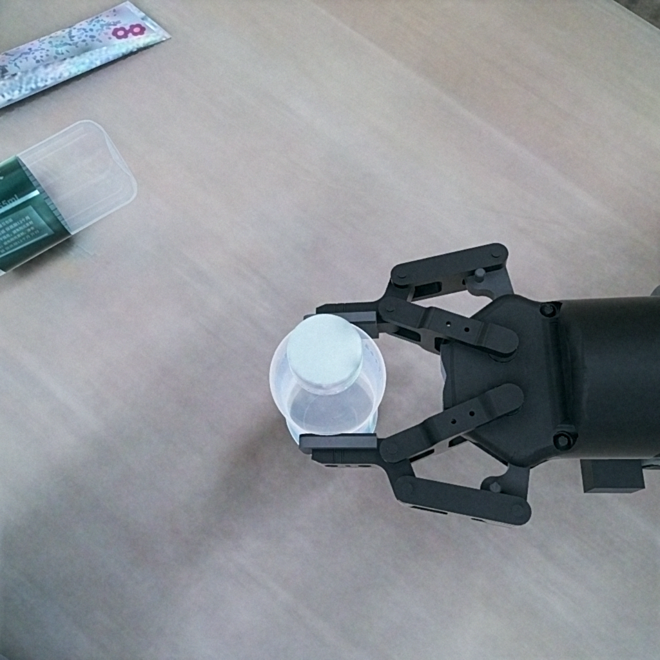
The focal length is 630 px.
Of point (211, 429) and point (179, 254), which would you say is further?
point (179, 254)

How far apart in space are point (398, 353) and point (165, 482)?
18.5 centimetres

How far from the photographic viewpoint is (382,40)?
531mm

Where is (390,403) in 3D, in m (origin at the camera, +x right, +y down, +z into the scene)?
(0.043, 0.052, 0.441)

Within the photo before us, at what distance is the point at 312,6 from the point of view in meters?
0.540

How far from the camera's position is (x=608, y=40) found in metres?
0.537

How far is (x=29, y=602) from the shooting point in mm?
399

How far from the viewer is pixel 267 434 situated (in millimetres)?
433

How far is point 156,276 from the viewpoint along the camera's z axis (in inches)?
18.31

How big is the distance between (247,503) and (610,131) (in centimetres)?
40.7

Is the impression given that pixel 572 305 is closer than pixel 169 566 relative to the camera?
Yes

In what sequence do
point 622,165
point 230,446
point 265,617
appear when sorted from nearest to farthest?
point 265,617 < point 230,446 < point 622,165

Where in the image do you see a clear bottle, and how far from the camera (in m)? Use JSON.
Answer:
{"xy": [78, 186], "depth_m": 0.424}

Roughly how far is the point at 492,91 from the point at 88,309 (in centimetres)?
36.6

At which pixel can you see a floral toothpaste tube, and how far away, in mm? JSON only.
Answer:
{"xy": [57, 64], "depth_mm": 493}

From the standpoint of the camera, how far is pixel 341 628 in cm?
39.9

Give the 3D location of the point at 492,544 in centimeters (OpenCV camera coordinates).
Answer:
(10.8, 14.2, 41.5)

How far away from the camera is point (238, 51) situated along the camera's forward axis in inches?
20.67

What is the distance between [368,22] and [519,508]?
43.6 centimetres
